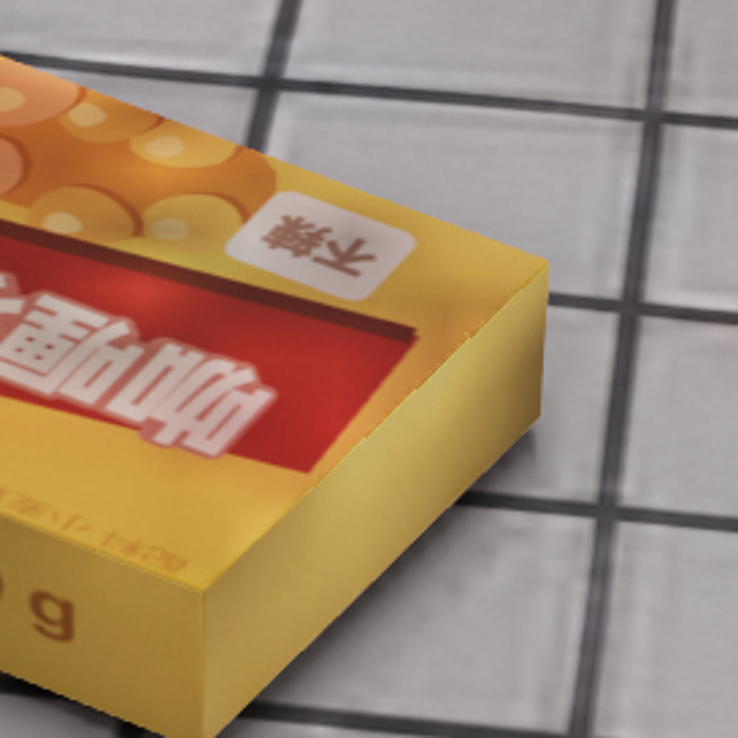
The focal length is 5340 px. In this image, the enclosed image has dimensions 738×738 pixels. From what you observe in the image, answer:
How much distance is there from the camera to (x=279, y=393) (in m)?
0.573

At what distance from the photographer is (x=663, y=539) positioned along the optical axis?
0.594m

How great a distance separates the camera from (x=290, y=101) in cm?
65.7

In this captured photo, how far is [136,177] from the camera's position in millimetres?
602

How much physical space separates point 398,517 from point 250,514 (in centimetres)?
3.0

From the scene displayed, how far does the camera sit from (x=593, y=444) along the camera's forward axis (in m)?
0.607

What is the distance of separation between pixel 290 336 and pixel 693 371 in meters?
0.059

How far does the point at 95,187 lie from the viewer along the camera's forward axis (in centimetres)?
60.1

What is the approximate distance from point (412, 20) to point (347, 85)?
0.054 feet

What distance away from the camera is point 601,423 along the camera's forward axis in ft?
2.002

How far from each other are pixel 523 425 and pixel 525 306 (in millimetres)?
18

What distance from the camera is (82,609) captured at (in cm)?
55.8

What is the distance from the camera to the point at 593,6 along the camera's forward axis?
67.5 cm

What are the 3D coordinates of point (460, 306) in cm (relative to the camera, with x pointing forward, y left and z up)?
(58.6, -1.0, 0.7)

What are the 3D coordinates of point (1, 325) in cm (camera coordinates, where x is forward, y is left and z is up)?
(58.1, 4.0, 0.5)

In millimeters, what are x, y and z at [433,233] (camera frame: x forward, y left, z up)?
(596, -7, 15)

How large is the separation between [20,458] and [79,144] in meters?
0.056
